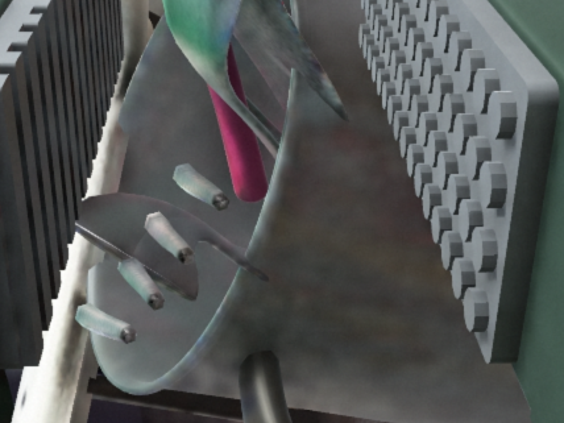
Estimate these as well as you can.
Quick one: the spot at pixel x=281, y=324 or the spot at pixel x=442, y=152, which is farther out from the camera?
The farther one is the spot at pixel x=281, y=324.
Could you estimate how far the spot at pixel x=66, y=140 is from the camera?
Estimated at 7.9 centimeters.
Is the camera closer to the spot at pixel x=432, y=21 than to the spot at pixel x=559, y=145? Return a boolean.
false
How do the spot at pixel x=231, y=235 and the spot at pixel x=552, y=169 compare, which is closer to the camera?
the spot at pixel x=552, y=169
